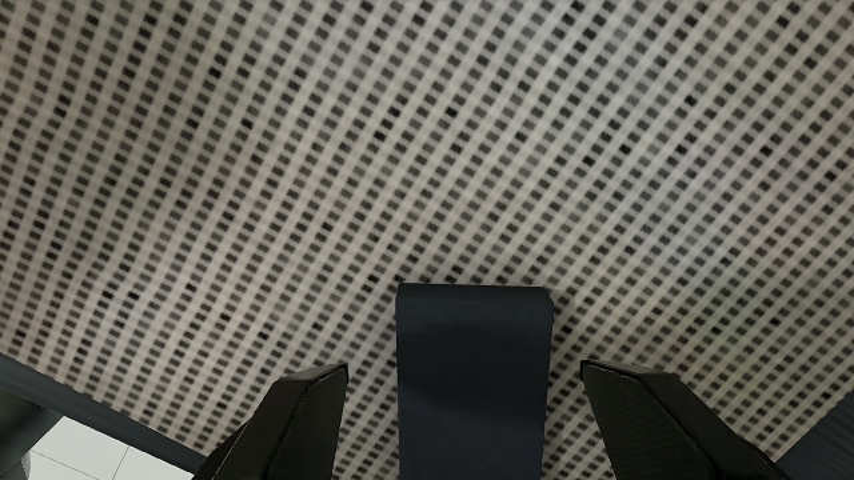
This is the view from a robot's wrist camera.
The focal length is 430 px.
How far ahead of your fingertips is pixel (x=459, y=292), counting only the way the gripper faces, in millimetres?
15 millimetres.
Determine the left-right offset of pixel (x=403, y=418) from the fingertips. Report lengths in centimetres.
Left 1.6 centimetres.
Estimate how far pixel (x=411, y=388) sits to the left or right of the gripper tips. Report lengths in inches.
Left 0.5 inches.
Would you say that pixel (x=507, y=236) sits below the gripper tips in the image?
No.
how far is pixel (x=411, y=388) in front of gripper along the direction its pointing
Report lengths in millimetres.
12 millimetres.
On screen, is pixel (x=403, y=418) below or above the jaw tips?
Below.
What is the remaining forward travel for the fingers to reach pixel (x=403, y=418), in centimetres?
1.2 centimetres.
